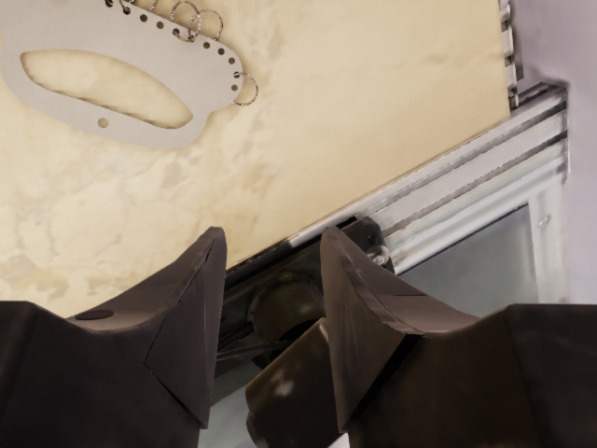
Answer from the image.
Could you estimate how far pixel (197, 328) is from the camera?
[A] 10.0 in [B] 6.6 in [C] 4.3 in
[C]

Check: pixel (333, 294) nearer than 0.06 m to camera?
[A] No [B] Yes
[A]

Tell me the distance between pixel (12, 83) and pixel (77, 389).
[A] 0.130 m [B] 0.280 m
[B]

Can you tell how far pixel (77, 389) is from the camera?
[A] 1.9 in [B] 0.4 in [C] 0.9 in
[A]

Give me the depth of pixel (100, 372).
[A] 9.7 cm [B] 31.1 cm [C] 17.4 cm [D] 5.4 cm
[D]

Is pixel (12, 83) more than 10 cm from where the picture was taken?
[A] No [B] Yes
[B]

